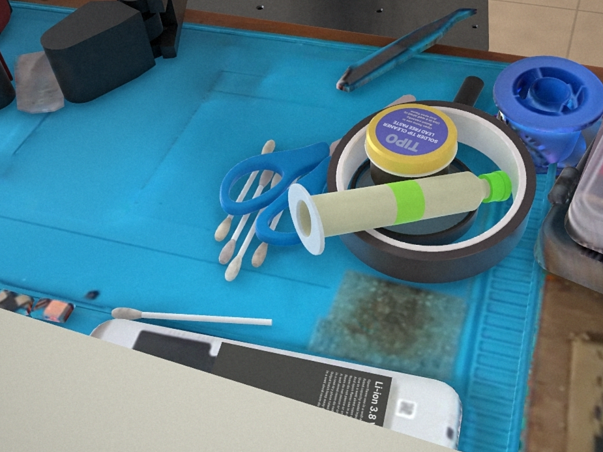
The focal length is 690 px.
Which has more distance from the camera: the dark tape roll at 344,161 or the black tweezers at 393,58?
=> The black tweezers is the farther one.
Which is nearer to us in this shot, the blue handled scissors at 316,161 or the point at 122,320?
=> Closer: the point at 122,320
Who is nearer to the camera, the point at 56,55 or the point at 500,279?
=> The point at 500,279 is nearer.
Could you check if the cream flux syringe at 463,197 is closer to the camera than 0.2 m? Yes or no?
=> No.
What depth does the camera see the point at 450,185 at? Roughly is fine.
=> That's 0.30 m.
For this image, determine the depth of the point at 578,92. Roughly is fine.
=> The depth is 0.34 m.
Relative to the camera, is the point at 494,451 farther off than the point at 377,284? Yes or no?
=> No.
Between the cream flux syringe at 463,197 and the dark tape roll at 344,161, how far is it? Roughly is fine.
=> It comes to 0.06 m.
